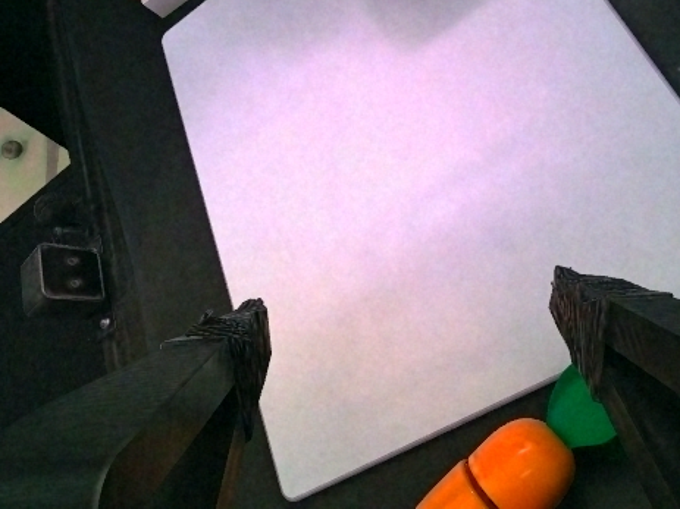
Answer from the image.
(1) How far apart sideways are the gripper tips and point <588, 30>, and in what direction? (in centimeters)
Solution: right by 11.4
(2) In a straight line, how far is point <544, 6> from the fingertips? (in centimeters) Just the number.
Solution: 26.2
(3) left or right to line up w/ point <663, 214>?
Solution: right
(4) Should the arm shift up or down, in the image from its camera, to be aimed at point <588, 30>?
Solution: up
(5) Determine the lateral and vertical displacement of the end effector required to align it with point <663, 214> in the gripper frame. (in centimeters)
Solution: right by 13.1, down by 5.2
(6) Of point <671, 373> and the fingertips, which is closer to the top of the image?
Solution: the fingertips
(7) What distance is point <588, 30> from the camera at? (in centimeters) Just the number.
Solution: 34.0
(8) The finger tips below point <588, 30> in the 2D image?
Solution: yes
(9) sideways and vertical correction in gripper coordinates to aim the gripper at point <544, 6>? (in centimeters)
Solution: right by 9.6, up by 2.1
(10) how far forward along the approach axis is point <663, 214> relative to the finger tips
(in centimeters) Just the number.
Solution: 13.4
